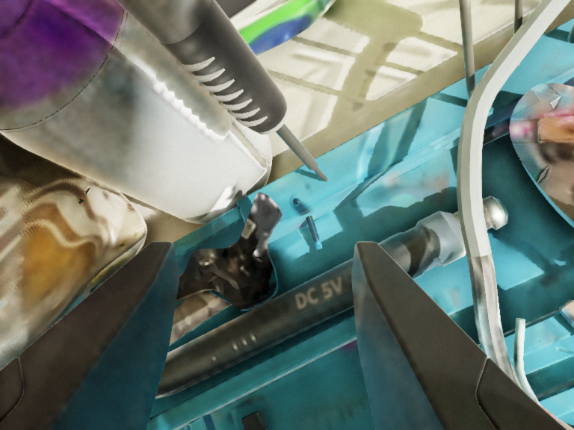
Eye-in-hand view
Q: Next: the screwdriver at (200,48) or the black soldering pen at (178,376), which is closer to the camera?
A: the screwdriver
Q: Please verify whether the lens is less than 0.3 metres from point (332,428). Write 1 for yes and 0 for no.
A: 1
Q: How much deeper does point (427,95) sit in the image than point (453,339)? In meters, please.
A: 0.082 metres
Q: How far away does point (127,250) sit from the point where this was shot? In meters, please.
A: 0.154 metres
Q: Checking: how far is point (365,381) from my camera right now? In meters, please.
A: 0.082 metres
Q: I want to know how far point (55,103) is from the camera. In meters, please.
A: 0.081 metres
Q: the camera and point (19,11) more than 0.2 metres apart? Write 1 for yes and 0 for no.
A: 0
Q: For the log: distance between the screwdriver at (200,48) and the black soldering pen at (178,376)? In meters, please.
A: 0.096 metres
